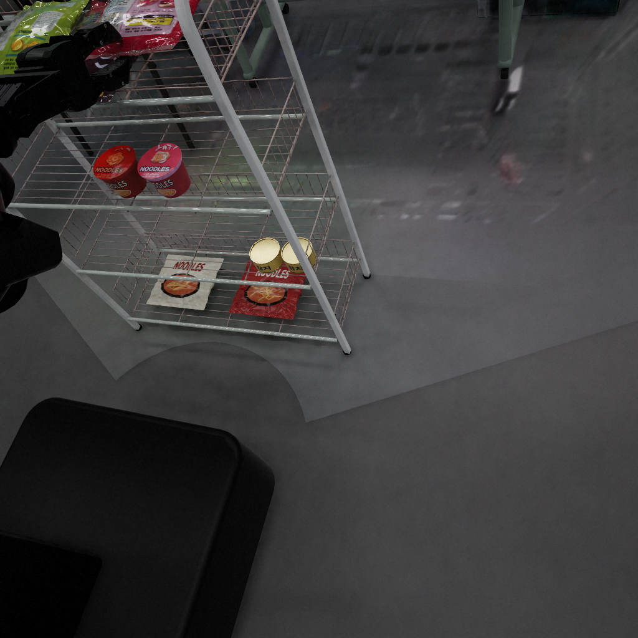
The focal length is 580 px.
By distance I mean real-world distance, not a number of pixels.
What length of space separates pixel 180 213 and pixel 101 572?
1237 mm

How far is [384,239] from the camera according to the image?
1740 mm

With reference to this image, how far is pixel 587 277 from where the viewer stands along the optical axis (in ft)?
4.953

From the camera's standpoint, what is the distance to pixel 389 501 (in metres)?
1.363

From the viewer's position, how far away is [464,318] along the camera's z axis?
5.062 ft

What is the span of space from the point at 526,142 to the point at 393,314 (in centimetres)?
70.1

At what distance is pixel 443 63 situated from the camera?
80.82 inches

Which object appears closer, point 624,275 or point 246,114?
point 624,275

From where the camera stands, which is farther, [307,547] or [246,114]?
[246,114]

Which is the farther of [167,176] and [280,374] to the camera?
[280,374]

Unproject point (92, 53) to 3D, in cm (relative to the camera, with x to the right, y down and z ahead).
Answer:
(-33.2, -38.9, 85.5)

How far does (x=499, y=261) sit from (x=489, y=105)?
61.5 cm

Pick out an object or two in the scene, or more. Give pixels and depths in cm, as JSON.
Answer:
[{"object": "red container", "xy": [119, 161], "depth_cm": 117.5}, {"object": "gold tin", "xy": [271, 252], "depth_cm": 135.5}, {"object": "white wire rack", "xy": [195, 43], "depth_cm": 78.9}]

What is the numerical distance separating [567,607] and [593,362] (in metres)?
0.551

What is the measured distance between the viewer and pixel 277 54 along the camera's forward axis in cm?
233.3

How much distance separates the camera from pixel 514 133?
1.811m

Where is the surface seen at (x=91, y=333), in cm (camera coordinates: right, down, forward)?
(-72.3, 4.5, 185.9)

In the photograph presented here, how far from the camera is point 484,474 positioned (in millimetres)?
1337
